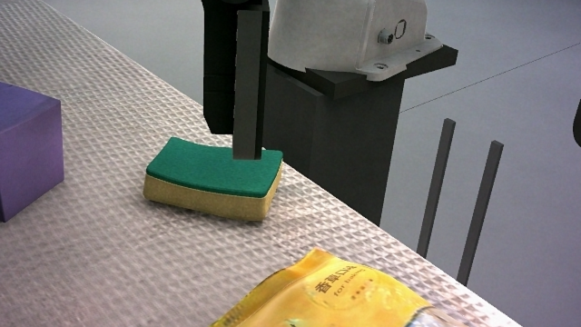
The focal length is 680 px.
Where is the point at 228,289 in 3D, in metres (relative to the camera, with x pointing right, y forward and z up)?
(-0.041, 0.448, -0.082)

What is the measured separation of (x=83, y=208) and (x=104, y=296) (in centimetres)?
10.3

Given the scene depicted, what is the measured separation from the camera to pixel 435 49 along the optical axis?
2.695ft

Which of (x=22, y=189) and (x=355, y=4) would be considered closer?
(x=22, y=189)

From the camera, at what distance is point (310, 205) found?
54.1 centimetres

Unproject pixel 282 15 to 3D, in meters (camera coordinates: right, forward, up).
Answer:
(-0.008, 0.752, 0.162)

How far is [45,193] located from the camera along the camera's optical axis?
0.53 metres

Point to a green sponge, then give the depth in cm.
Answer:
(179,164), 52.6 cm

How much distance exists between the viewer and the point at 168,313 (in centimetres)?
42.5

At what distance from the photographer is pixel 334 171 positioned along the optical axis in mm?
803

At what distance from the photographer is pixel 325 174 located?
0.80 meters

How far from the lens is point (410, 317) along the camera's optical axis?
0.38 m

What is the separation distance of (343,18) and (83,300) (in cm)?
42.1

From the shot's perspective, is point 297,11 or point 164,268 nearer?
point 164,268

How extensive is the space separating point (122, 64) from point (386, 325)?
19.42 inches

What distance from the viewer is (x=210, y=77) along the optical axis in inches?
5.97

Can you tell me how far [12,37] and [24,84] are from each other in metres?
0.14

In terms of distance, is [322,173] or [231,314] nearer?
[231,314]
